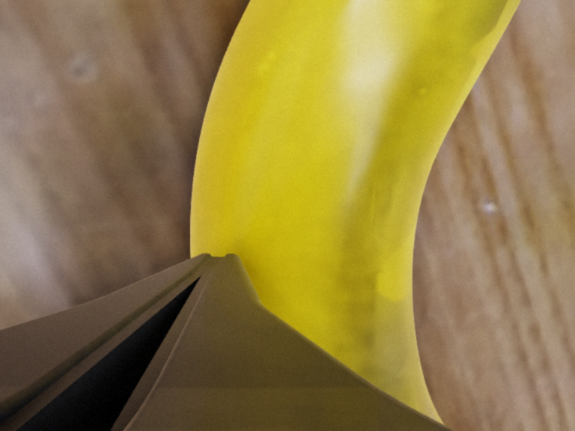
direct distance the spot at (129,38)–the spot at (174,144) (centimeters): 2.0
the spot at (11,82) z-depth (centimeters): 11.1
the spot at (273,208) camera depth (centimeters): 9.4
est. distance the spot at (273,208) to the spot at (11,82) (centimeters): 5.3
